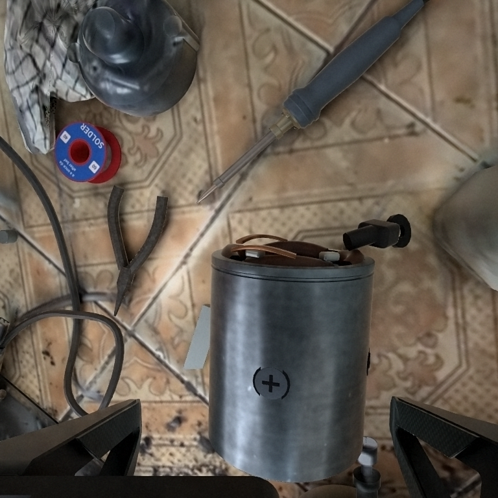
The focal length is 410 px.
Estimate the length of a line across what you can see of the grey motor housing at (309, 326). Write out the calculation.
Real size ≈ 12.4 cm
Opposite edges: (307, 481), (311, 242)
Apparent size = √((311 − 307)² + (481 − 242)²) = 239 px
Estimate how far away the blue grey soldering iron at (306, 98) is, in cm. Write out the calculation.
Real size ≈ 2.5 cm
Opposite edges: (296, 88), (320, 112)
Apparent size = √((320 − 296)² + (112 − 88)²) = 34 px
Distance from the camera = focal length × real size / apparent size = 410 × 2.5 / 34 = 30.1 cm
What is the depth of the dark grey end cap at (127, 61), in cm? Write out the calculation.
Real size ≈ 9.3 cm
Opposite edges: (94, 95), (177, 12)
Apparent size = √((177 − 94)² + (95 − 12)²) = 117 px
Distance from the camera = focal length × real size / apparent size = 410 × 9.3 / 117 = 32.6 cm
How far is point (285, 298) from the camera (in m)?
0.177
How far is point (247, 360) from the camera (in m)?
0.186
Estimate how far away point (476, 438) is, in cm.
10.1
